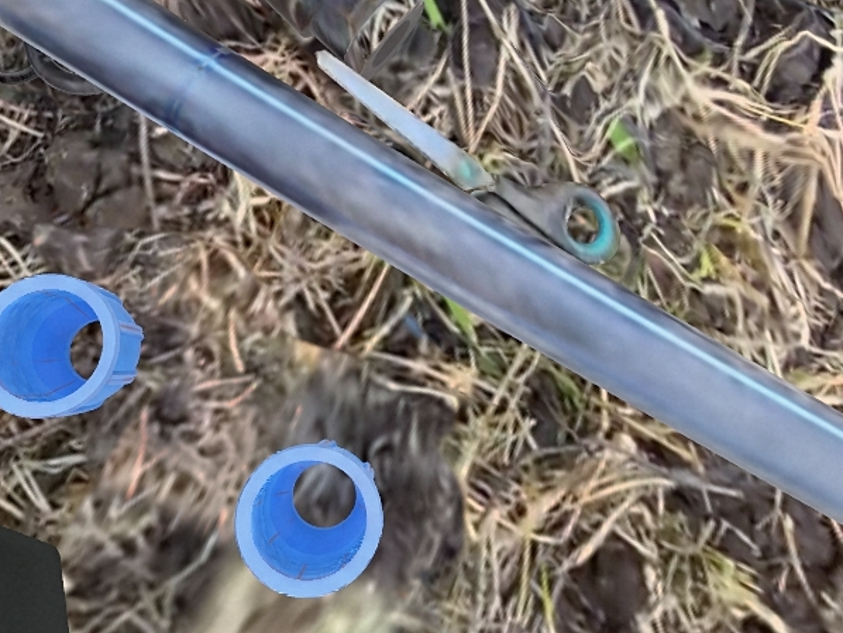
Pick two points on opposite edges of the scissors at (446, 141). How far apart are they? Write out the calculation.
Real span ≈ 16.4 cm
Edge pixels: (317, 64), (619, 244)
Span in the image = √((619 - 317)² + (244 - 64)²) = 352 px
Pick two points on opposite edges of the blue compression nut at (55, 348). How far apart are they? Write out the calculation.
Real span ≈ 5.3 cm
Edge pixels: (44, 417), (67, 276)
Span in the image = √((67 - 44)² + (417 - 276)²) = 143 px
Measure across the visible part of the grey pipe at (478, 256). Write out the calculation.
Real span ≈ 2.7 cm
Edge pixels: (452, 300), (503, 215)
Span in the image = √((503 - 452)² + (300 - 215)²) = 99 px
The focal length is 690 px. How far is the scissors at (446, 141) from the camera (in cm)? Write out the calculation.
Distance from the camera = focal length × real span / span in the image = 690 × 16.4 / 352 = 32.1 cm
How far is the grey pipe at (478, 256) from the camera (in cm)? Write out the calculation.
Distance from the camera = focal length × real span / span in the image = 690 × 2.7 / 99 = 18.8 cm
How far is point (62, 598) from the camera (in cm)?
7.1
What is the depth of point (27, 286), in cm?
26.4
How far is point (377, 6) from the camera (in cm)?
30.0
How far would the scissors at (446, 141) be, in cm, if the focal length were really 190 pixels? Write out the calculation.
Distance from the camera = focal length × real span / span in the image = 190 × 16.4 / 352 = 8.9 cm
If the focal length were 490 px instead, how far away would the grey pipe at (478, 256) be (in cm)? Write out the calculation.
Distance from the camera = focal length × real span / span in the image = 490 × 2.7 / 99 = 13.4 cm
